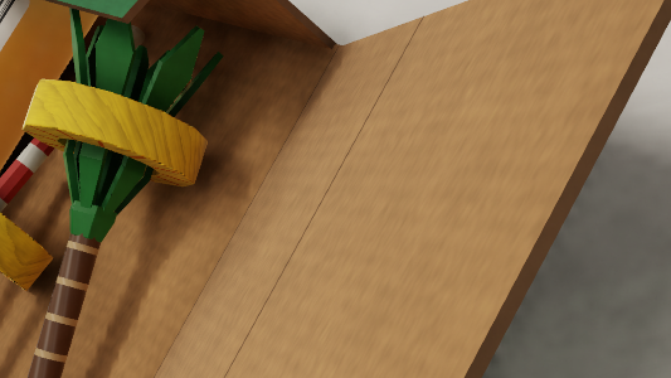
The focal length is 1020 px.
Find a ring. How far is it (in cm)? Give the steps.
Location: (101, 110)
Endpoints: (30, 102), (201, 159)
Apparent size = sqrt((201 - 30)**2 + (159 - 102)**2) = 180 px
True size ~ 5.2 cm
Depth = focal length * true size / apparent size = 1020 * 5.2 / 180 = 29.5 cm
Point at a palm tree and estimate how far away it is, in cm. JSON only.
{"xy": [120, 175], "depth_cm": 29.6}
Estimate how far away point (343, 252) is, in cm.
21.1
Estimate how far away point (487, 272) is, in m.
0.152
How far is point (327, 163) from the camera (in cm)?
25.4
